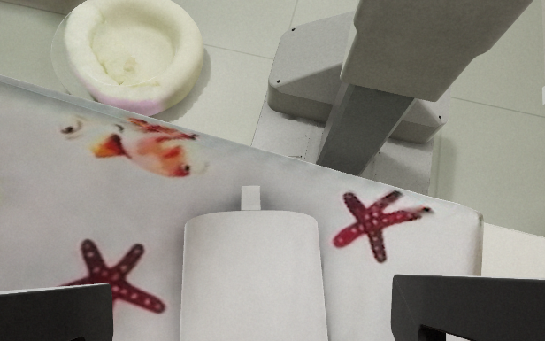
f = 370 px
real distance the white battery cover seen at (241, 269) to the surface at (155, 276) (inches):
1.4
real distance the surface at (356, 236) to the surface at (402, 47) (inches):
18.1
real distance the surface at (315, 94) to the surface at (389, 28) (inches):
18.6
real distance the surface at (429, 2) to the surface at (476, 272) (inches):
16.2
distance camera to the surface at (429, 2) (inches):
17.8
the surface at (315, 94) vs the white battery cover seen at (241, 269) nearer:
white battery cover seen at (241, 269)
